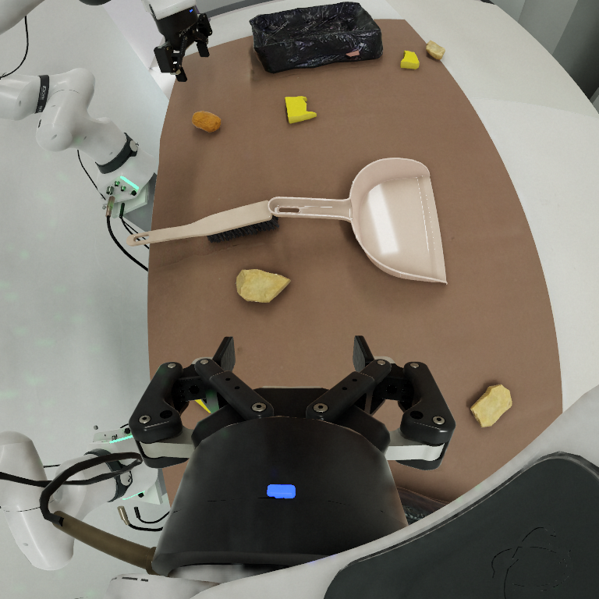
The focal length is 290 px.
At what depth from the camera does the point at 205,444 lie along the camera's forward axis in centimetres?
7.9

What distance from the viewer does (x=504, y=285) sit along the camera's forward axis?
43.5 centimetres

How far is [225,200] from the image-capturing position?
55.0 centimetres

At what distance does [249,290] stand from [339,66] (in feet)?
2.085

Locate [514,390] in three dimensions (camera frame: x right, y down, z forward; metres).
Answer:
(0.376, 0.159, 0.397)

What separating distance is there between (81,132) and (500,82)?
108.5 cm

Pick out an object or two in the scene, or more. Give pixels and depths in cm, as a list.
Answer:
- beige dustpan [397, 190]: 49.6 cm
- brush [236, 221]: 47.5 cm
- black bag lined bin [288, 44]: 53.1 cm

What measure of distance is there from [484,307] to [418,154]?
0.328m

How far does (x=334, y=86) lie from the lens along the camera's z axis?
1.891ft

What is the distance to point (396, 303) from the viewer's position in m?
0.461

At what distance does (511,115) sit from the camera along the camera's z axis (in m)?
0.498

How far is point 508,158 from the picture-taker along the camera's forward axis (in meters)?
0.479

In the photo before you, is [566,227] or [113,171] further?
[113,171]

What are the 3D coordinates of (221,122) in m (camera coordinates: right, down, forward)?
(-0.191, -0.432, 0.602)

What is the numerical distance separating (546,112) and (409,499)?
0.986m

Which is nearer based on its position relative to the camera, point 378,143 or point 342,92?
point 378,143

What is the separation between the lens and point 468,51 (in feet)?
1.835

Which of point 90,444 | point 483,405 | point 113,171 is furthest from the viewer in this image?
point 113,171
